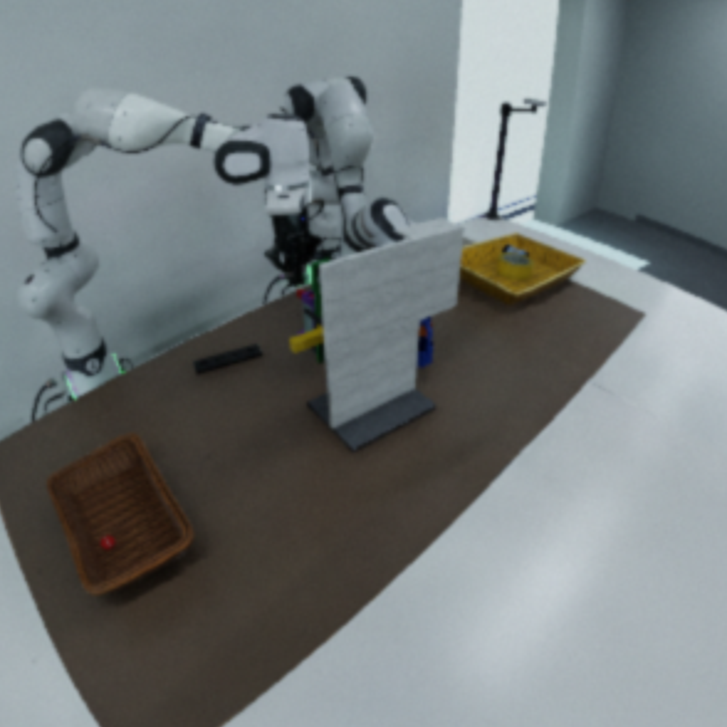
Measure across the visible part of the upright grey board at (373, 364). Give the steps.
Physical size ≈ 36.0 cm
Edges: (365, 447), (387, 244)
Size in pixels = √((387 - 365)² + (447 - 244)²) = 204 px
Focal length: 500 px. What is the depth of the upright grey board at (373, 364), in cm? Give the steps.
Distance = focal length · physical size / size in pixels = 500 · 36.0 / 204 = 88.2 cm
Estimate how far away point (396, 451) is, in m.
0.895
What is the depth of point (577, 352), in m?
1.166
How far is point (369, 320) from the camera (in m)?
0.835
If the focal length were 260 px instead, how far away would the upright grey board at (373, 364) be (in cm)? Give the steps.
Distance = focal length · physical size / size in pixels = 260 · 36.0 / 204 = 45.9 cm
